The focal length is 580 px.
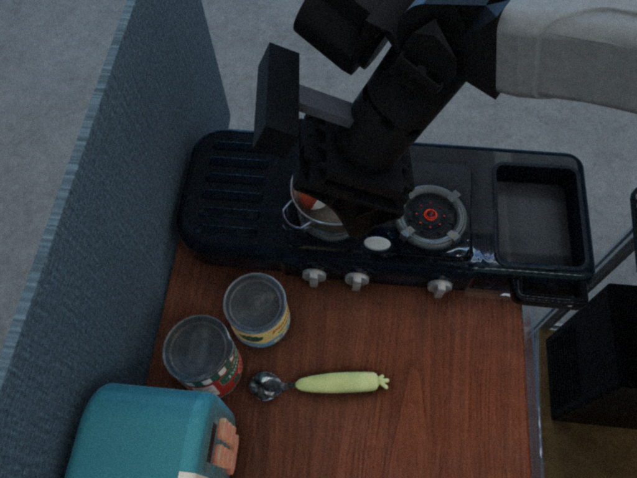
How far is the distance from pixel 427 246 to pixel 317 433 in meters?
0.228

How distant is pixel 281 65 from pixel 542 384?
3.027 feet

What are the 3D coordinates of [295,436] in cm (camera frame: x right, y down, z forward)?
(-2.3, 20.3, 59.5)

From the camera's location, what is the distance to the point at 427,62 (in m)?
0.343

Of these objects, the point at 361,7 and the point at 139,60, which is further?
the point at 139,60

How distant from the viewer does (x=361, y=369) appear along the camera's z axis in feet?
2.046

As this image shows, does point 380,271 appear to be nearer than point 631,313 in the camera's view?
Yes

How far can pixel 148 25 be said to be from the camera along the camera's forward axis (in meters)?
0.565

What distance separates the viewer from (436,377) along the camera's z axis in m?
0.618

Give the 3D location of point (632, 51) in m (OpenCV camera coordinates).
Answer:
(0.151, -0.090, 0.279)

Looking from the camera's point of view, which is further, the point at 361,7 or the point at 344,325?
the point at 344,325

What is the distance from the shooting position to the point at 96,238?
0.492 metres

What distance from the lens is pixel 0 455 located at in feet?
1.243

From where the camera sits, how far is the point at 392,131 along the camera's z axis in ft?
1.394

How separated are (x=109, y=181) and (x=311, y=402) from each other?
302 mm

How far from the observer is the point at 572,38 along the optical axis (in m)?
0.289

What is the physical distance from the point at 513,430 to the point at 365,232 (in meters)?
0.258
